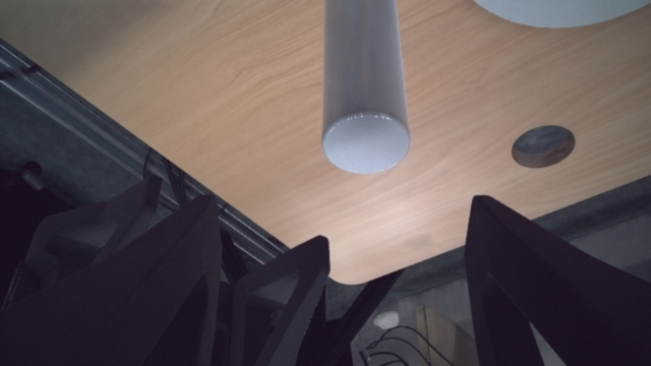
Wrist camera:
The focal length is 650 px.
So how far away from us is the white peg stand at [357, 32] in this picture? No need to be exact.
16cm.

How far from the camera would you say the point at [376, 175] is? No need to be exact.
55cm.

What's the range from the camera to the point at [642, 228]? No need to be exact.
159cm.

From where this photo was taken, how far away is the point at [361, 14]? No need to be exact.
16cm.

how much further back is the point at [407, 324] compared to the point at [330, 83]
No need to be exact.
180cm.

